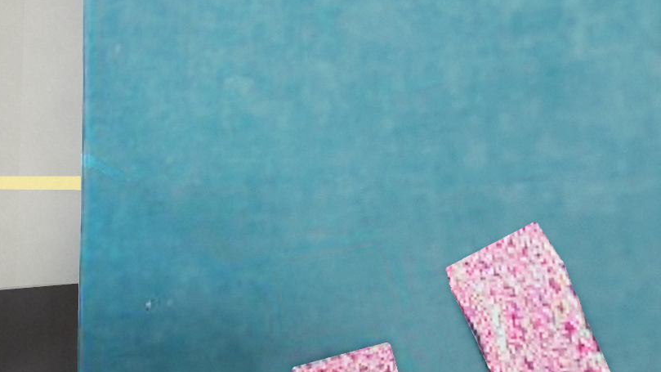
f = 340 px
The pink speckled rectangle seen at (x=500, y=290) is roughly 9.7 centimetres across.
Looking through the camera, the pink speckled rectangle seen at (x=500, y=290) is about 29.7 centimetres away.
